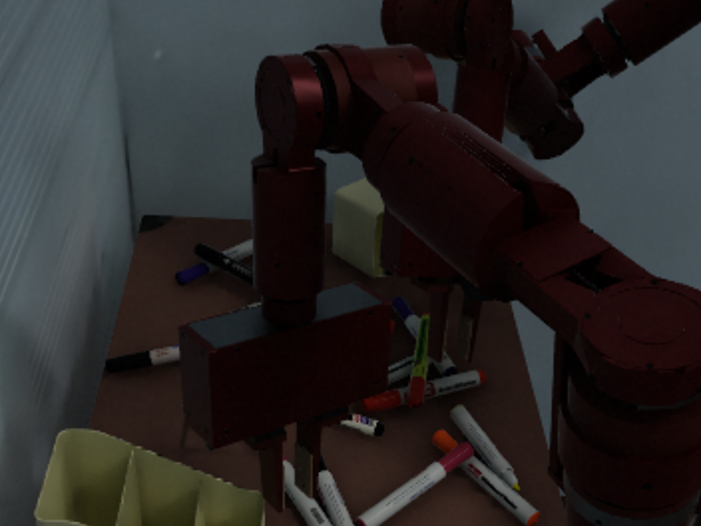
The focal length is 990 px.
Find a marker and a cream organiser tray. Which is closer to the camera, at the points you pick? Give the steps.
Marker: at (492, 483), depth ≈ 89.1 cm
Cream organiser tray: at (124, 505), depth ≈ 70.7 cm
Comparison: 70.7 < 89.1
Closer to the camera: cream organiser tray
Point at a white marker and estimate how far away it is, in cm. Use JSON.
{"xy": [401, 495], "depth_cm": 85.9}
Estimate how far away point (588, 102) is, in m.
1.436
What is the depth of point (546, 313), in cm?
46.4
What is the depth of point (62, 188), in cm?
101.6
